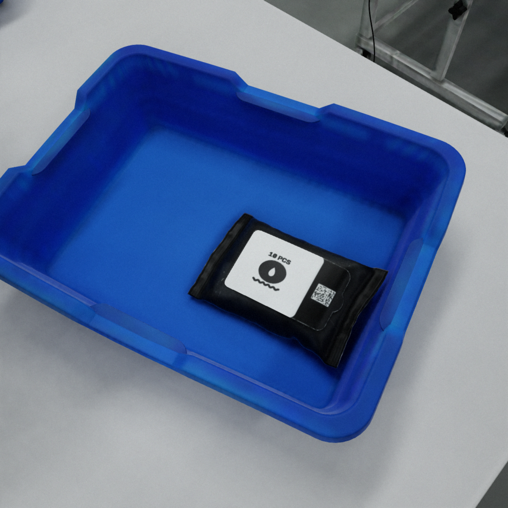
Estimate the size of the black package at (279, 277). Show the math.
Actual size ≈ 13.1 cm
Opposite edges: (217, 246), (357, 317)
Size in the image = √((357 - 217)² + (317 - 246)²) = 157 px
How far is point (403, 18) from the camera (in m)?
1.658
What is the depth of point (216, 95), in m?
0.429
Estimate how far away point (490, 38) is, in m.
1.587
